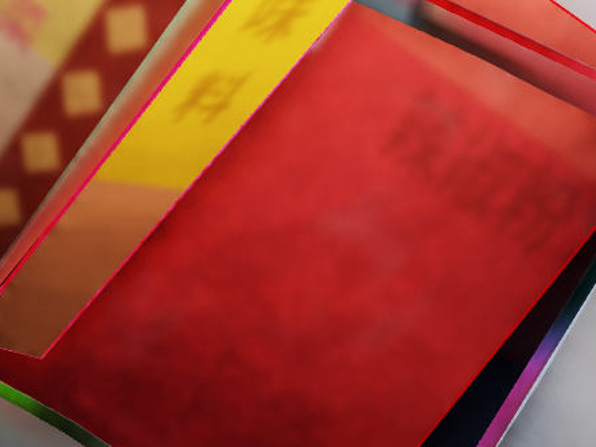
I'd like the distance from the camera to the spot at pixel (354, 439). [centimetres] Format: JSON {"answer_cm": 17.9}
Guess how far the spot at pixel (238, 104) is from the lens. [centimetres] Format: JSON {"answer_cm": 15.8}
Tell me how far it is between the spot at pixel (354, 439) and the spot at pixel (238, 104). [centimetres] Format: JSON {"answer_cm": 4.9}
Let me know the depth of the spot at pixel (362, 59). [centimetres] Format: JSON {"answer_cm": 17.1}
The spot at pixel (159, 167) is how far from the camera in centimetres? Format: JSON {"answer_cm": 16.5}
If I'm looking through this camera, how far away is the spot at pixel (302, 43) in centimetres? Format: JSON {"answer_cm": 15.2}
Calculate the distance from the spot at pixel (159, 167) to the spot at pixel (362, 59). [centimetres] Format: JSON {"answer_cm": 3.0}
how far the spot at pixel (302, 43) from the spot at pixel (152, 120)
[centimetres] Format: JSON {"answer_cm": 2.1}
